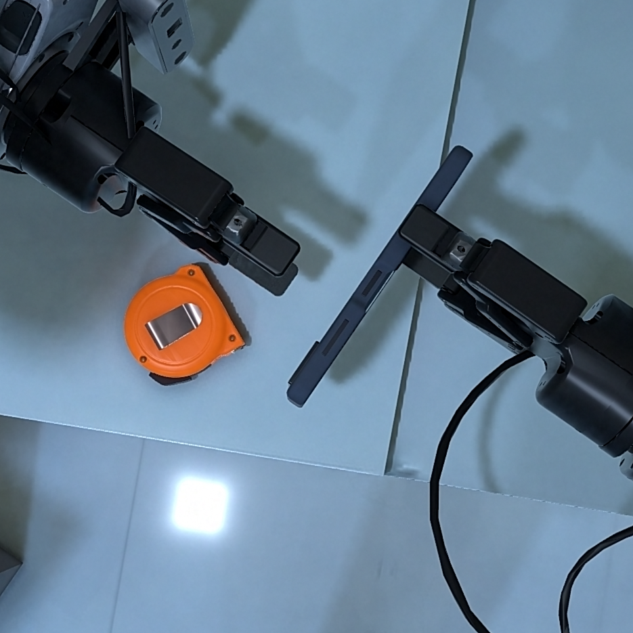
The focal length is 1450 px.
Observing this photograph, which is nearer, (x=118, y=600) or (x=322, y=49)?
(x=322, y=49)

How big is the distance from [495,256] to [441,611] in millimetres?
1127

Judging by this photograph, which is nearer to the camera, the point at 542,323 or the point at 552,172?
the point at 542,323

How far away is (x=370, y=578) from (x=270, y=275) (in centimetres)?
101.3

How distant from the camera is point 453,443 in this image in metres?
0.990

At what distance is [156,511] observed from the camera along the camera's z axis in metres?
1.818

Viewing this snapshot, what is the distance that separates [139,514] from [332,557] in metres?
0.247

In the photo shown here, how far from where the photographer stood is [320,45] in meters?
0.987

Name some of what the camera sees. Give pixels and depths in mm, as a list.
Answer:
- orange tape measure (159, 323): 937 mm

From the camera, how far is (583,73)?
101.2 cm

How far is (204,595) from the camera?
71.26 inches

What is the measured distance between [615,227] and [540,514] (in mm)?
877

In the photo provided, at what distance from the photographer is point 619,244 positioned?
3.289ft

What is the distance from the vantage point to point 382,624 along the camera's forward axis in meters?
1.808

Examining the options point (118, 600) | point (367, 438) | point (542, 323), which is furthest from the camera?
point (118, 600)

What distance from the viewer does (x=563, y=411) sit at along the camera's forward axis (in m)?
0.810

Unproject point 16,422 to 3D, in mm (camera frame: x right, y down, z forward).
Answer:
(-377, 134, 1827)

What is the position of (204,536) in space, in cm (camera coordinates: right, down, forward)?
(-14.1, 27.5, 181.6)
